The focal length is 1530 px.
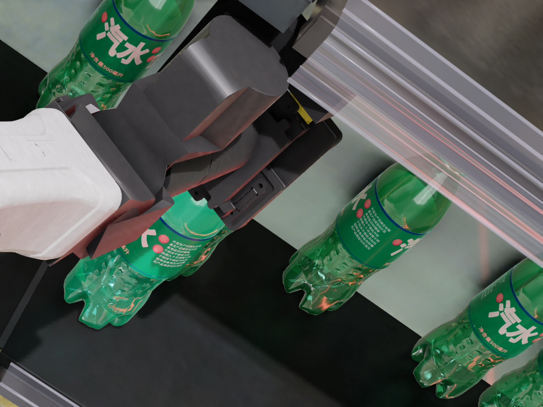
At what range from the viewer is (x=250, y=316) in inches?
50.57

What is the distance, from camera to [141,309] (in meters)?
1.223

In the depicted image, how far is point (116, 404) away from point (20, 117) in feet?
0.857

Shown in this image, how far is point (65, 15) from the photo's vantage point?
1263 mm

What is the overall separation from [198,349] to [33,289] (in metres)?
0.146

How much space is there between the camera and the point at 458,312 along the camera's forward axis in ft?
4.454

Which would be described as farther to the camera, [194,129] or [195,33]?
[195,33]

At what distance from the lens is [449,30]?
0.891 meters

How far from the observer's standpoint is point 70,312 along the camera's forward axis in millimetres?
1181

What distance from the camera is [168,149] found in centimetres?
83.7

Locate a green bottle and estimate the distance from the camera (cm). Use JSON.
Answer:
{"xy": [368, 215], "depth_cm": 123.3}

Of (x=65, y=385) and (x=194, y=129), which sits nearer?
(x=194, y=129)

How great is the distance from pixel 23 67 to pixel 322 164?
26.5cm

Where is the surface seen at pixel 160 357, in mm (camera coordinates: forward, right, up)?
(1207, -87, -121)

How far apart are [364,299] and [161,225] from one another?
1.117 feet

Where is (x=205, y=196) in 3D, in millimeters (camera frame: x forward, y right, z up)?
(987, -42, 5)

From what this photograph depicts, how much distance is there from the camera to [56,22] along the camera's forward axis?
4.167 ft

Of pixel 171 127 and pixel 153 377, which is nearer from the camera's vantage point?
pixel 171 127
